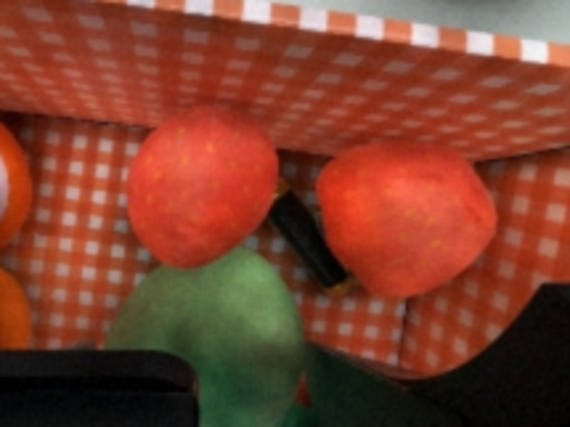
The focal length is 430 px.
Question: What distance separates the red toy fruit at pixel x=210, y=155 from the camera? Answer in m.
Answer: 0.118 m

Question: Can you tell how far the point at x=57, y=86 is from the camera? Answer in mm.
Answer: 114 mm

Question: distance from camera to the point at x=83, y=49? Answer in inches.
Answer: 3.5 in

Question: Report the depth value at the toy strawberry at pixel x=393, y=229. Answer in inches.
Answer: 5.6 in

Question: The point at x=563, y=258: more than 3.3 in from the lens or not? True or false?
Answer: true

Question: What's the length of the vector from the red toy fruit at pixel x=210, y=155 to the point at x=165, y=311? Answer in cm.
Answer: 5.0 cm

